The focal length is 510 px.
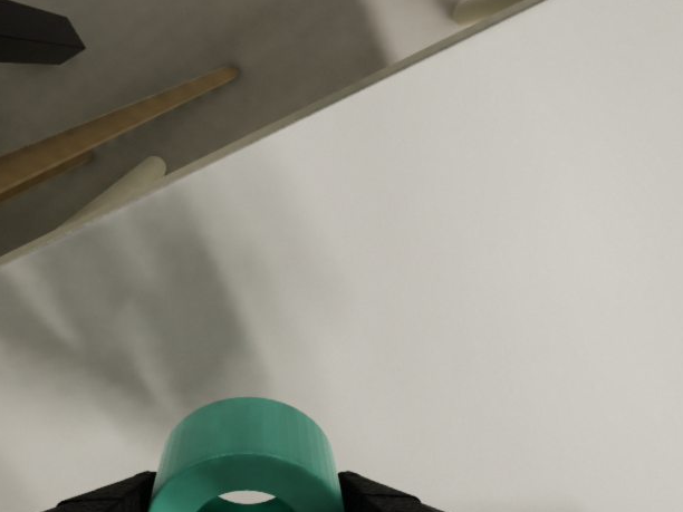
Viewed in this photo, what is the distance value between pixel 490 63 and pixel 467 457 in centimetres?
12.0

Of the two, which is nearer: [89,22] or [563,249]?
[563,249]

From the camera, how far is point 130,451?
154 mm

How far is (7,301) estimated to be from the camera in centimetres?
13.2

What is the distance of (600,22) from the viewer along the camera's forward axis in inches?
5.25

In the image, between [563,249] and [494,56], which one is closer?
[494,56]

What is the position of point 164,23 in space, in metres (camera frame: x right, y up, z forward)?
(-0.268, 0.350, 0.745)

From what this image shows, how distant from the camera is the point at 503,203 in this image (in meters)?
0.14

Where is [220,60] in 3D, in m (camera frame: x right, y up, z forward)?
(-0.189, 0.302, 0.776)

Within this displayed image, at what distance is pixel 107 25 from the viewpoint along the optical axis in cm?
73.1

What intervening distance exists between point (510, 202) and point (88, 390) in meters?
0.13

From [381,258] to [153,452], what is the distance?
3.72 inches

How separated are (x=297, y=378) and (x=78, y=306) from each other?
0.221ft

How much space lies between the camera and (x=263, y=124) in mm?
819

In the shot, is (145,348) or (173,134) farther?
(173,134)

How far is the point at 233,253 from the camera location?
13.8 cm

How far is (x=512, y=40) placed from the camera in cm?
13.1
